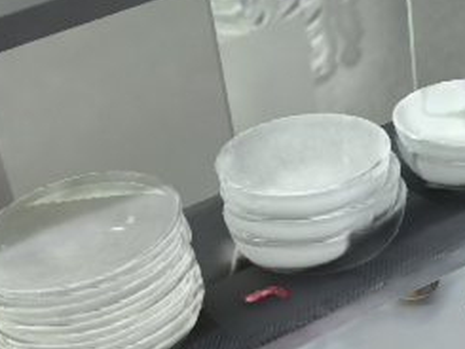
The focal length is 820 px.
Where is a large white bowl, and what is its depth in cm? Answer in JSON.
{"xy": [145, 222], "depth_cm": 88.4}
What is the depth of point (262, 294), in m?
0.893
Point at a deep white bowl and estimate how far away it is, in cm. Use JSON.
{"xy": [327, 158], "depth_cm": 100.9}
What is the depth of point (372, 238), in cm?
88.4
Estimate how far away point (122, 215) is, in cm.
90.7
